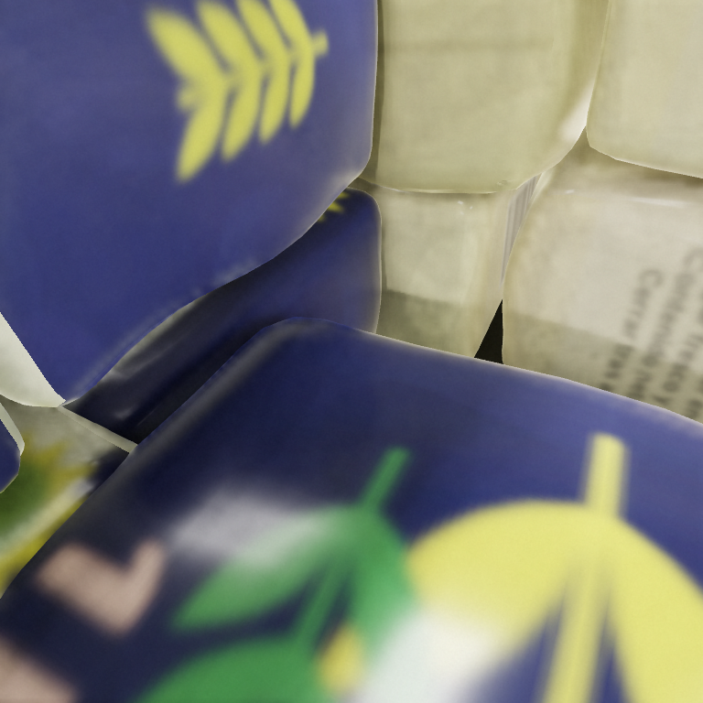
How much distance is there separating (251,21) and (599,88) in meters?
0.072

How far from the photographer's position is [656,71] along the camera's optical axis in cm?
9.2

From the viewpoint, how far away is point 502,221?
146 mm

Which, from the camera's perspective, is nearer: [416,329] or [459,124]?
[459,124]

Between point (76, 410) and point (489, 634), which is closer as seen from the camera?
point (489, 634)

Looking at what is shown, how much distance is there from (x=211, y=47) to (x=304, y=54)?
0.074 ft

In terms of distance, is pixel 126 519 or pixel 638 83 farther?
pixel 638 83

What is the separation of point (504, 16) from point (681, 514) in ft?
0.303

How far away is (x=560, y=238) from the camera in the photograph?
4.79 inches

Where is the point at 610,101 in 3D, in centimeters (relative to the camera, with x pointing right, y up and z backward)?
(5.2, 5.0, -9.9)

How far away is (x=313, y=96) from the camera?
0.273 feet

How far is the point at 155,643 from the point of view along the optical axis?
1.77 inches

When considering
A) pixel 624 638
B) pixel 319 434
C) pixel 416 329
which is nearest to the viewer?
pixel 624 638

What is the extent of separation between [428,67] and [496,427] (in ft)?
0.271

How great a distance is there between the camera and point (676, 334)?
11.8cm

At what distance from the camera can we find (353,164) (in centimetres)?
10.6

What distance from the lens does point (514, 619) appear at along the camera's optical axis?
0.043m

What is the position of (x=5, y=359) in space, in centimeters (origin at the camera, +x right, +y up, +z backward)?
(-3.9, -0.1, -5.5)

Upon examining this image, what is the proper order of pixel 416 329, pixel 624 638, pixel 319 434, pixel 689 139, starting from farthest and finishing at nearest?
pixel 416 329
pixel 689 139
pixel 319 434
pixel 624 638

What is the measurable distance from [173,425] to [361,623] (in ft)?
0.124

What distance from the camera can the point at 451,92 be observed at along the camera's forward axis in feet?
0.348

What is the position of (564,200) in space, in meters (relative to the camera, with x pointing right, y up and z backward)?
(0.051, 0.036, -0.119)

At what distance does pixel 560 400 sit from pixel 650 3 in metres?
0.075
